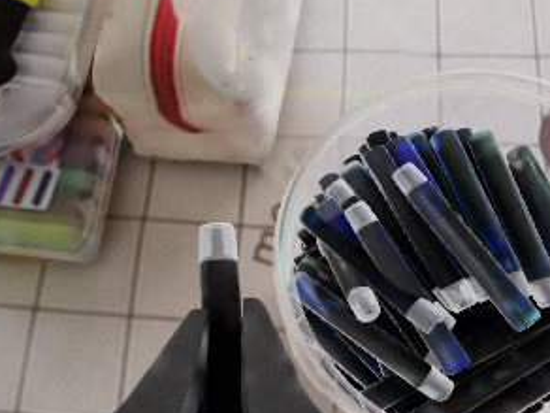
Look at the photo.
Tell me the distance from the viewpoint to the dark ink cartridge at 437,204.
170 mm
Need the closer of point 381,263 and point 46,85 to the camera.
point 381,263
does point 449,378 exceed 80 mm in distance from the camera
yep
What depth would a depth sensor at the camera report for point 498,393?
173 mm
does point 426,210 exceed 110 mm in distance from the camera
yep
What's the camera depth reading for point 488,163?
181 mm
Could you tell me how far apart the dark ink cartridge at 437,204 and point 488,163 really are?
23 mm
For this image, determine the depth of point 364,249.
182 mm
